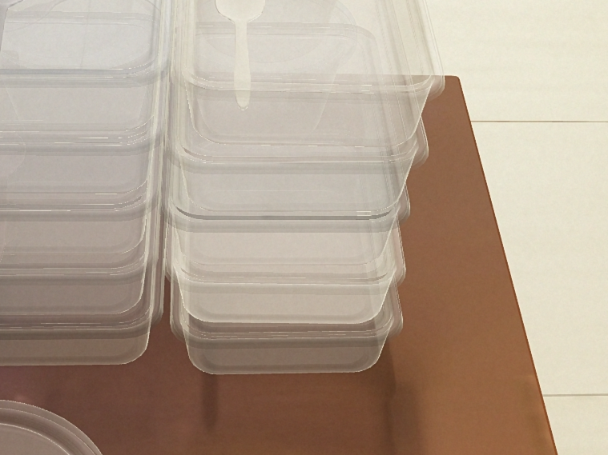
Q1. Does the surface at (533, 210) or the clear plastic box at (279, 189) sit farther from the camera?
A1. The surface at (533, 210).

Q2. Going by depth from the camera, is the surface at (533, 427) the nearer one relative to the surface at (580, 89)?
A2. Yes.

Q3. Give me the range from the camera to the surface at (530, 261).
A3. 111.3 cm.

Q4. From this vantage point, how far off is the surface at (385, 449)?
A4. 57.8 cm.

